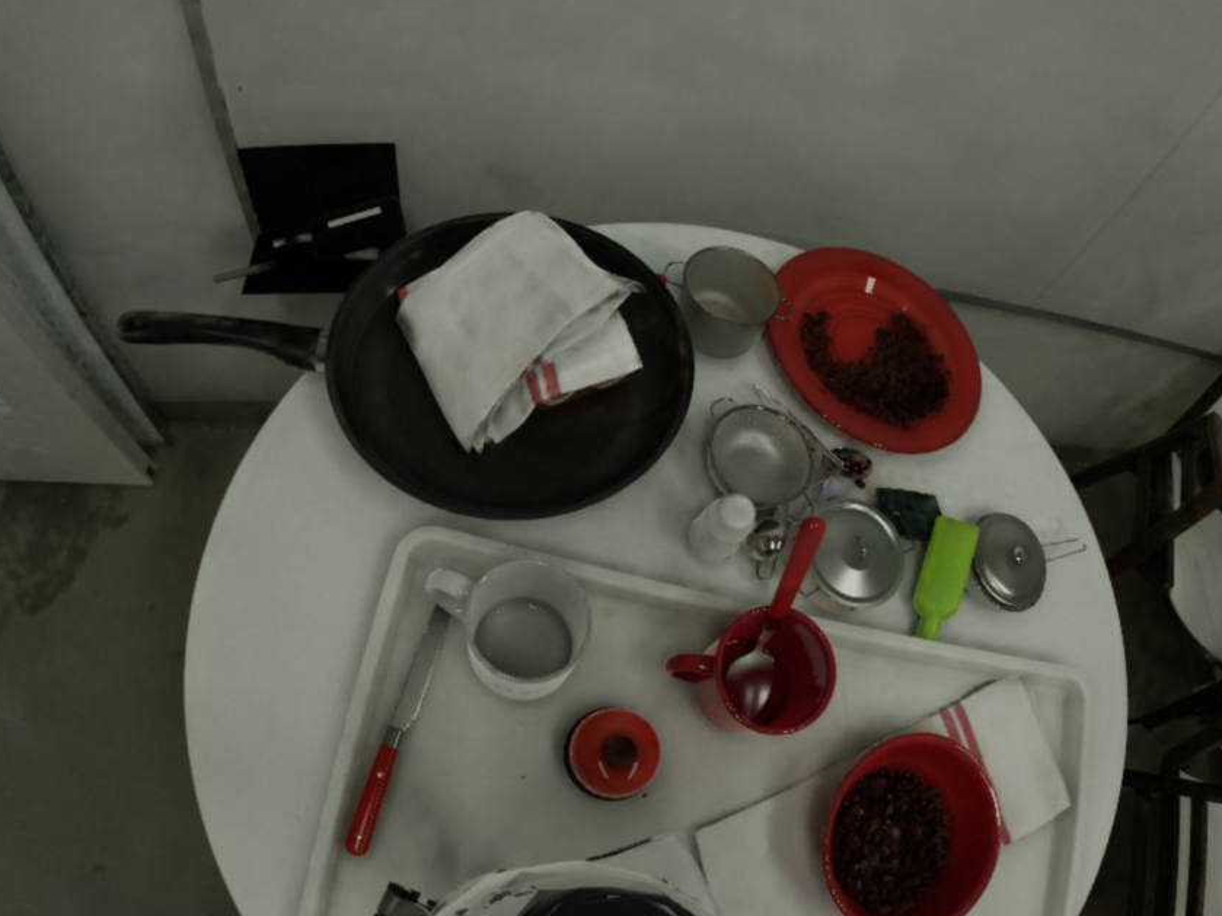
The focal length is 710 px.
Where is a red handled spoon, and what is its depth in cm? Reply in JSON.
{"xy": [750, 691], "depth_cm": 52.5}
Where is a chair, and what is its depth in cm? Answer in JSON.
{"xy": [1211, 880], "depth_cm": 85.1}
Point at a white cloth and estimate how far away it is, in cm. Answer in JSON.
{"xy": [495, 305], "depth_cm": 56.2}
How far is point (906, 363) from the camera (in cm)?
69.8
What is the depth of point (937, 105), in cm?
68.0
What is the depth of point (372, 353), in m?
0.603
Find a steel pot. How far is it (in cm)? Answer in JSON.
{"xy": [742, 289], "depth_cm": 68.2}
